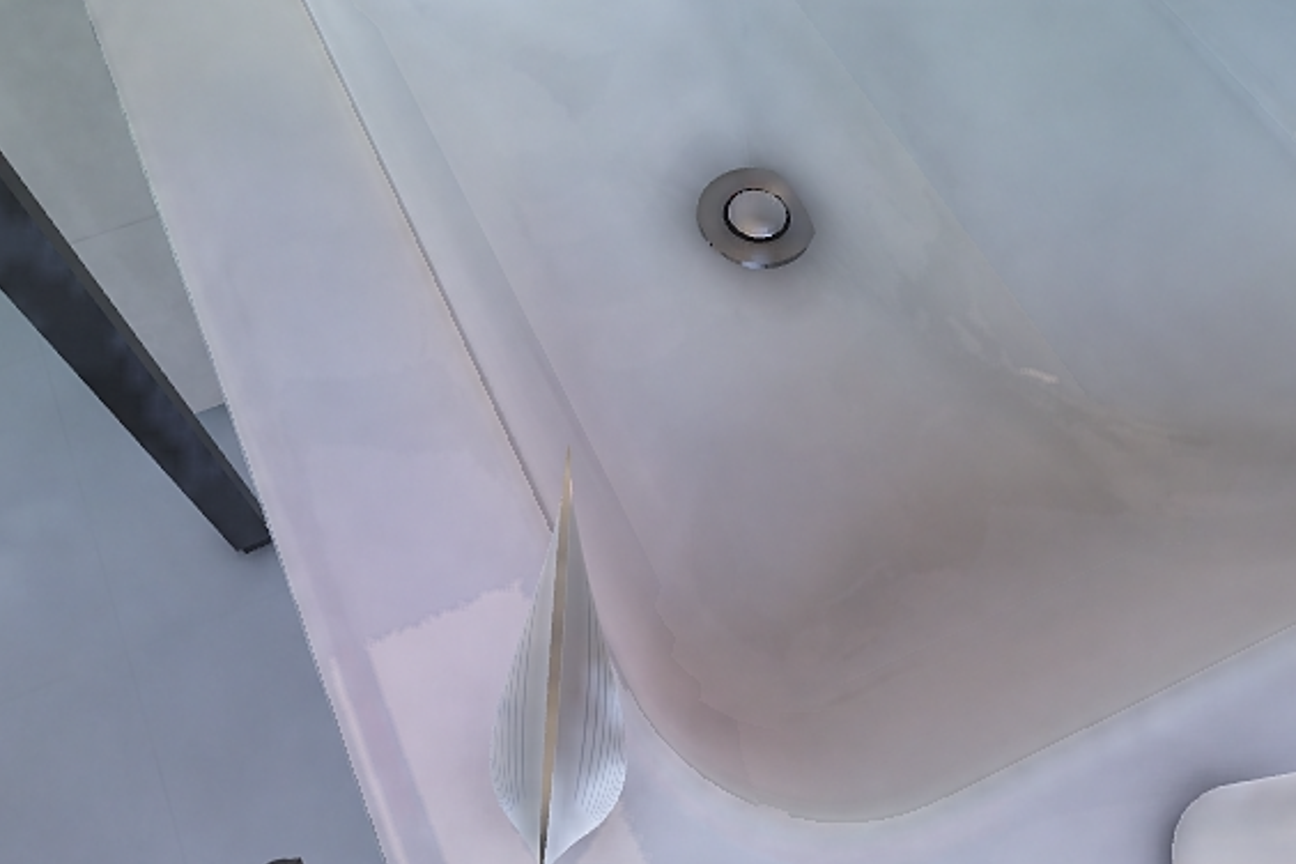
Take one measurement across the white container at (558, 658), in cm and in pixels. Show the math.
Physical span: about 4.6 cm
Edge pixels: (558, 507), (558, 856)
Apparent span = 856 - 507 = 349 px
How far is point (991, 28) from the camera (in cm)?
40.1
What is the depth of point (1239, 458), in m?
0.351
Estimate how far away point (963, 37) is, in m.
0.414
